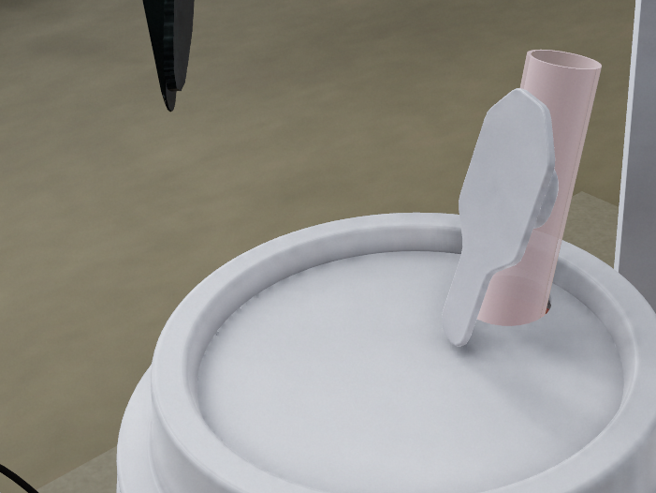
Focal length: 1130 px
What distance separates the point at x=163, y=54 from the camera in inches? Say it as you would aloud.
Nine inches.
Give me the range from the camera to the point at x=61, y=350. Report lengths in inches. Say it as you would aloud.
Sixty-nine inches.
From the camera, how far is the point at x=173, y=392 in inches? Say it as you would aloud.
Six inches.
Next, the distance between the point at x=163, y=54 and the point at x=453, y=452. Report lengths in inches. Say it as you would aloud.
Four inches.
